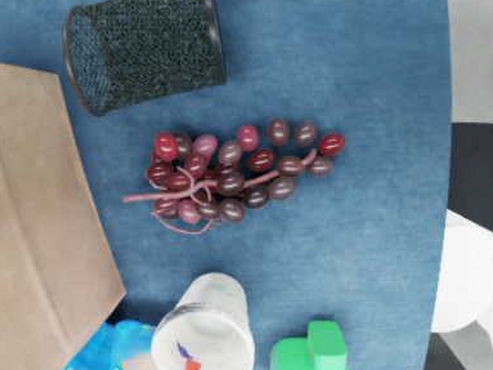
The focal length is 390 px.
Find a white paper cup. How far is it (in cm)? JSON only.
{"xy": [224, 344], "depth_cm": 31.9}
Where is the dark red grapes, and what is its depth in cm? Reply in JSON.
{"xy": [318, 165], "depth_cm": 29.7}
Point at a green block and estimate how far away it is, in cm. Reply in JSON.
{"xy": [294, 361], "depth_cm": 31.7}
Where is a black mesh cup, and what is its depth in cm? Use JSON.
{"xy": [210, 4], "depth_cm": 21.1}
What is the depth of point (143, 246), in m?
0.33
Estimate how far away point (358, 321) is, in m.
0.35
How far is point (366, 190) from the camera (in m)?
0.32
